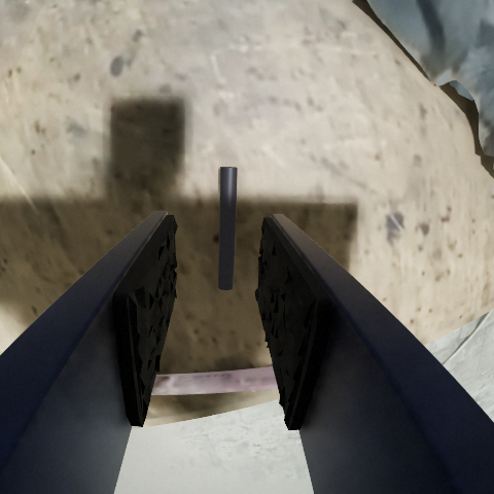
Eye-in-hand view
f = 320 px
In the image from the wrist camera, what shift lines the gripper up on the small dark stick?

right: 4 millimetres, up: 1 millimetre

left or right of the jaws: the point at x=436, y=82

right

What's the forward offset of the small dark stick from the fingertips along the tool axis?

24 millimetres

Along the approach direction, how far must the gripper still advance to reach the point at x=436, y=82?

28 millimetres

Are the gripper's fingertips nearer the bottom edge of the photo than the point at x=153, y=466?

no

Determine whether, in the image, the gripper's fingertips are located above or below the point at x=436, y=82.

below

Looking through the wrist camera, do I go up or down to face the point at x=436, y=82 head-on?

up

